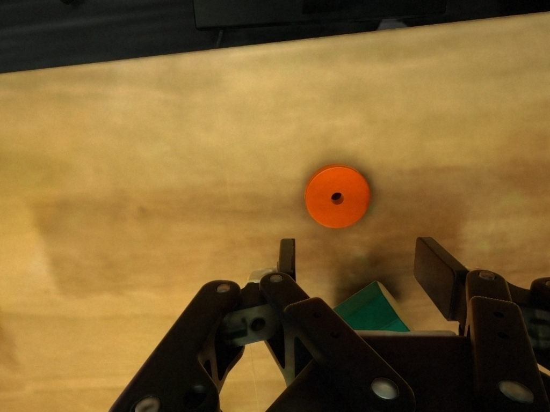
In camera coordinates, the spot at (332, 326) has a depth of 8.5 centimetres.
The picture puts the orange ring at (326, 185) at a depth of 18.5 centimetres.
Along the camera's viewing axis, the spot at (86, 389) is 25.1 centimetres out.
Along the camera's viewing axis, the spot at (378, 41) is 17.1 centimetres out.
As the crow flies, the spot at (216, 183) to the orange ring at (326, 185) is 6.6 centimetres.
